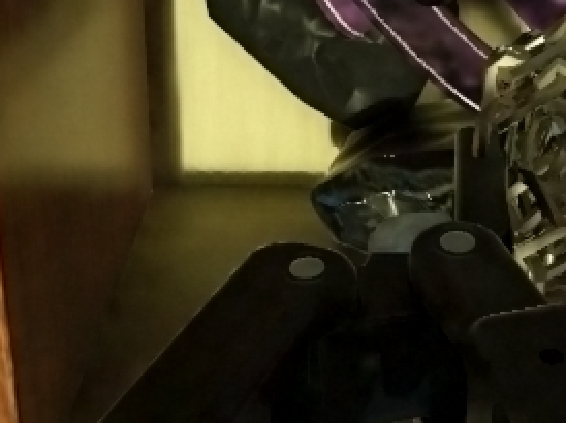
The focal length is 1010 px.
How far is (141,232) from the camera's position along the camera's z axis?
15.79 inches

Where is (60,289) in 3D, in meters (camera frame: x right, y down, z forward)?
(-0.060, 0.021, 0.291)

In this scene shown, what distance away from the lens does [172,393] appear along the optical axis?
0.101m

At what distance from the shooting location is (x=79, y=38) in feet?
0.987

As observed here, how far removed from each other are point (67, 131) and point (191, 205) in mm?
135

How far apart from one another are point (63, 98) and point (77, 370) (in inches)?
3.28

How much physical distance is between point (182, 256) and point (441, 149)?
0.104 metres

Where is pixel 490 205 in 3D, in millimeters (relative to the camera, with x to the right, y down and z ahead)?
(28, -1, 136)

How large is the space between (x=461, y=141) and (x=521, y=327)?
2.42 inches

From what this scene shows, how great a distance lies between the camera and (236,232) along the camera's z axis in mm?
401

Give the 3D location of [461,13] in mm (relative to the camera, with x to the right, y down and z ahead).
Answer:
(72, -80, 399)

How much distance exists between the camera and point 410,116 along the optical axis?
0.400m

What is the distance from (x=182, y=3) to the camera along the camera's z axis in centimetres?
40.2

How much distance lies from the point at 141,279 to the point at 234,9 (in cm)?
10.9

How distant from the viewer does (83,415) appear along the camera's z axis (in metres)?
0.301

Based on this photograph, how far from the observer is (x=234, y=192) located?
0.432 metres

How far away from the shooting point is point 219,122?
1.392 feet
